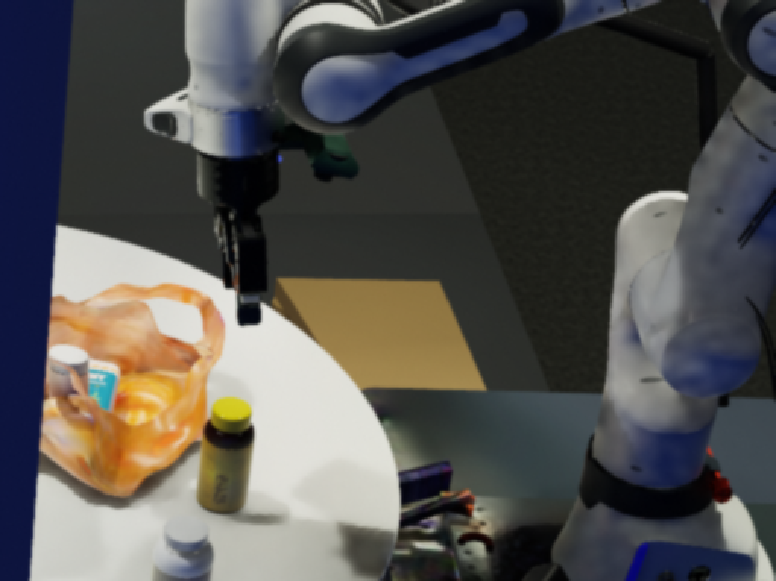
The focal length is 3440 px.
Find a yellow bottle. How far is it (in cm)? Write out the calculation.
Position in the image: (216, 475)
Endpoints: (199, 463), (250, 470)
Span in pixels = √((250 - 199)² + (470 - 463)²) = 51 px
Actual span ≈ 5.0 cm
Distance from the camera = focal length × actual span / span in pixels = 3440 × 5.0 / 51 = 337.3 cm
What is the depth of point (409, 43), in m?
2.986
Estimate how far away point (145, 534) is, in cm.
330.9
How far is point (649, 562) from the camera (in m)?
3.367
